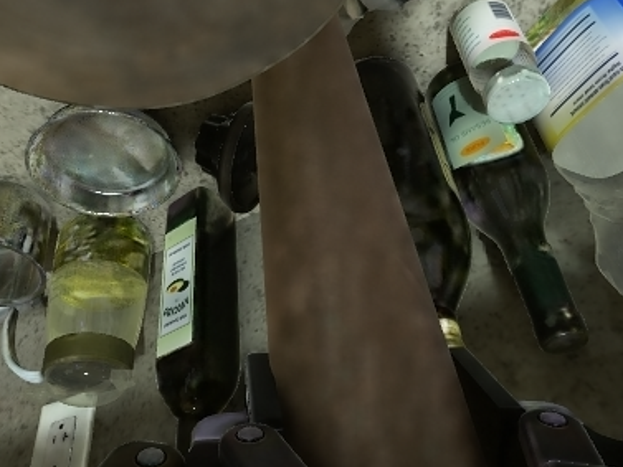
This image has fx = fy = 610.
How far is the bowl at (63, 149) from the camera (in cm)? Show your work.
Actual size ≈ 13.3 cm
Edge pixels: (25, 156), (181, 167)
Apparent size = √((181 − 25)² + (167 − 156)²) = 156 px
Distance from the camera = focal length × actual size / apparent size = 610 × 13.3 / 156 = 52.0 cm
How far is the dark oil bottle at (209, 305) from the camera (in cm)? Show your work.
Actual size ≈ 6.9 cm
Edge pixels: (160, 305), (239, 305)
Apparent size = 239 − 160 = 79 px
Distance from the camera = focal length × actual size / apparent size = 610 × 6.9 / 79 = 53.3 cm
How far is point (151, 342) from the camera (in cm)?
60.5
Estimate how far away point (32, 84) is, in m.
0.145
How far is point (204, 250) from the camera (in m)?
0.546
